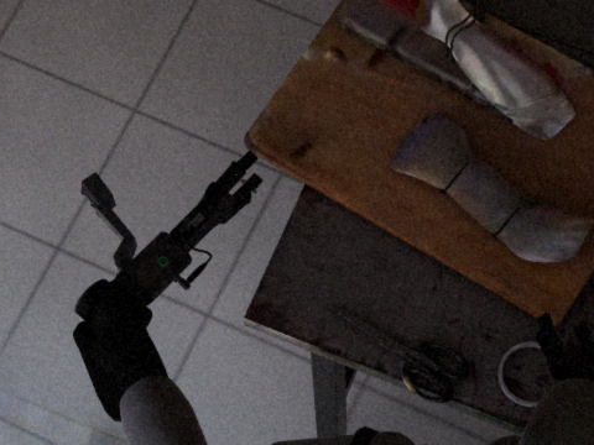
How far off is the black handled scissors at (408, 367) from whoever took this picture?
The black handled scissors at (408, 367) are at a depth of 7.9 ft.
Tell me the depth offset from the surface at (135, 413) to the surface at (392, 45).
The distance from the camera to the surface at (392, 45) minus the distance to the surface at (135, 413) comes out to 1.1 ft.
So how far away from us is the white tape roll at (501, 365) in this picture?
The distance between the lens and the white tape roll at (501, 365) is 7.9 ft.
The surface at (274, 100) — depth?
The camera depth at the surface at (274, 100) is 8.4 ft.
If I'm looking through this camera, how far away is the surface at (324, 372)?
Measured from the camera, the surface at (324, 372) is 9.3 ft away.
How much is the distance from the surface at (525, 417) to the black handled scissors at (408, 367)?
The 3D distance between the surface at (525, 417) and the black handled scissors at (408, 367) comes to 0.5 ft.
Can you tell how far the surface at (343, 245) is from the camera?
From the viewpoint of this photo, the surface at (343, 245) is 8.2 ft away.
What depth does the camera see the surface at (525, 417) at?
From the viewpoint of this photo, the surface at (525, 417) is 7.9 ft away.
